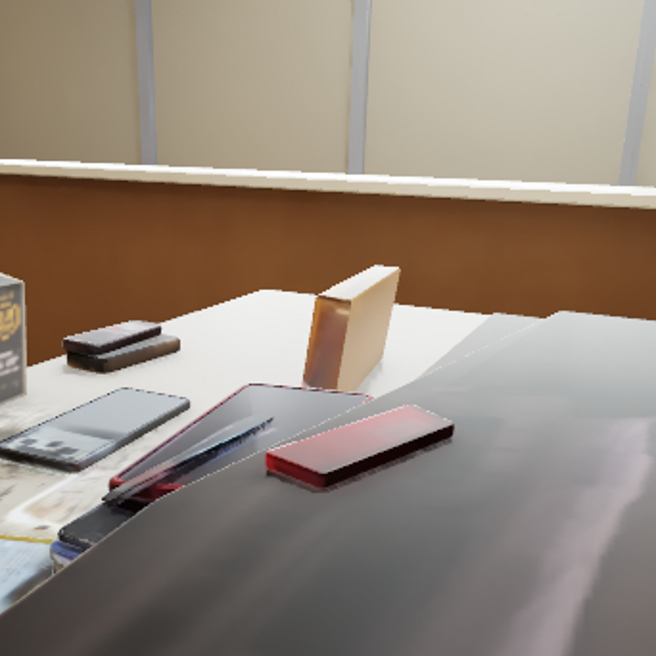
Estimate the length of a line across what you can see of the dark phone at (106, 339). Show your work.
True size ~ 10.6 cm
Edge pixels: (65, 350), (162, 326)
Apparent size = sqrt((162 - 65)**2 + (350 - 326)**2) = 100 px
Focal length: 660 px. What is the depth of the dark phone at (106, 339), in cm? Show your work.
Depth = focal length * true size / apparent size = 660 * 10.6 / 100 = 70.0 cm
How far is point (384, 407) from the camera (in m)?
0.244
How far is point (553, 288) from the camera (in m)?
1.204
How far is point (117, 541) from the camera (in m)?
0.154
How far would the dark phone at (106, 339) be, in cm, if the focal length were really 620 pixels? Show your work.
Depth = focal length * true size / apparent size = 620 * 10.6 / 100 = 65.7 cm
